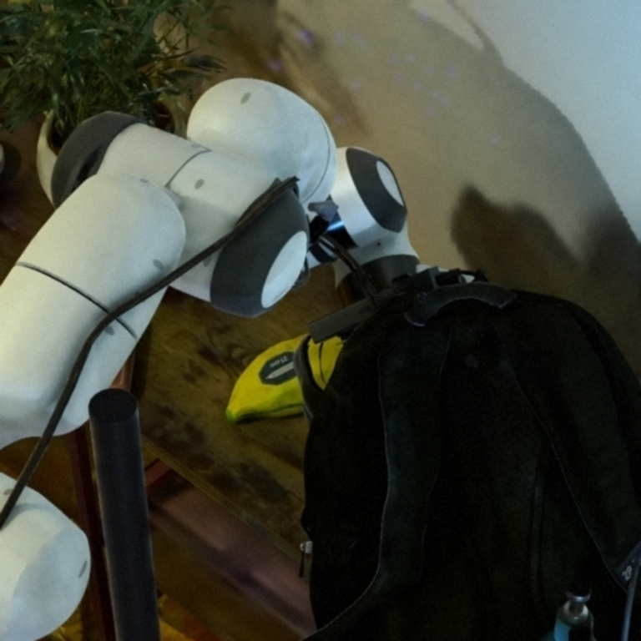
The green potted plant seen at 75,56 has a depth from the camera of seven feet.
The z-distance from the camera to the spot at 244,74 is nine feet.
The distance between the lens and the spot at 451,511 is seven feet.
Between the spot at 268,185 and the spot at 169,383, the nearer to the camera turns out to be the spot at 268,185.
